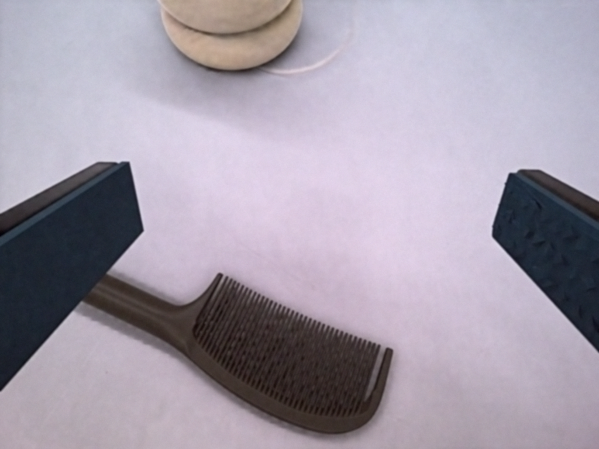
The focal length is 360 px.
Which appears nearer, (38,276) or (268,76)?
(38,276)

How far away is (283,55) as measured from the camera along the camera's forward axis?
276 millimetres

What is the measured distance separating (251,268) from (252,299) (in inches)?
0.83

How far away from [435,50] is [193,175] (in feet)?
0.68

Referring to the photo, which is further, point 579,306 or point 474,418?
point 474,418

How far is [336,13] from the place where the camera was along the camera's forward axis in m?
0.29

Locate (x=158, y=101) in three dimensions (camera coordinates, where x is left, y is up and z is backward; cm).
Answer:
(10.2, 8.9, -25.9)

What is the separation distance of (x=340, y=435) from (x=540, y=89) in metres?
0.27

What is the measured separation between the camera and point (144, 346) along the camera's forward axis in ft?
0.64

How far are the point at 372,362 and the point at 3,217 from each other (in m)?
0.17

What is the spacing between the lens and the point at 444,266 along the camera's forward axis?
212 mm

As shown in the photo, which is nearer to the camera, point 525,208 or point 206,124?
point 525,208

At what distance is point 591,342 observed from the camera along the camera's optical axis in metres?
0.06

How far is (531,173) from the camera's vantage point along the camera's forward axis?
0.283ft

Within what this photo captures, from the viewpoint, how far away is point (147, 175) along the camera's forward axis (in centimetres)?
23.6

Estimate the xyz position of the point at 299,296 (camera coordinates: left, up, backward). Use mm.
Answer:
(0, -41, -206)

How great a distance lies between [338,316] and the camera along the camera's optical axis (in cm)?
20.1

